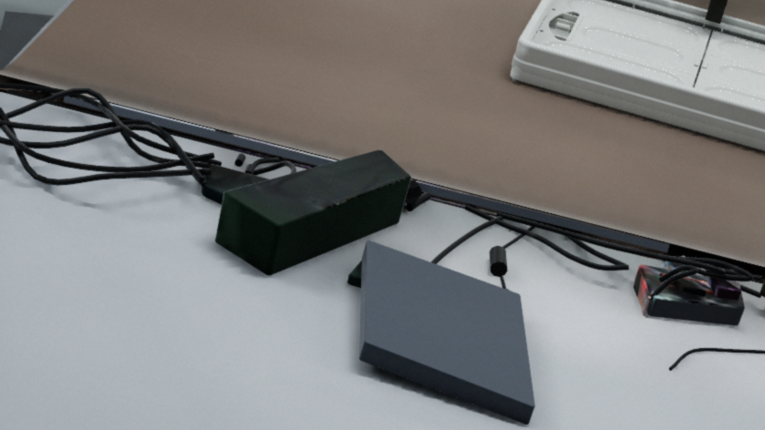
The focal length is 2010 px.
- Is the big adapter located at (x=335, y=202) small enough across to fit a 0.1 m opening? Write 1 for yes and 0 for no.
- 1
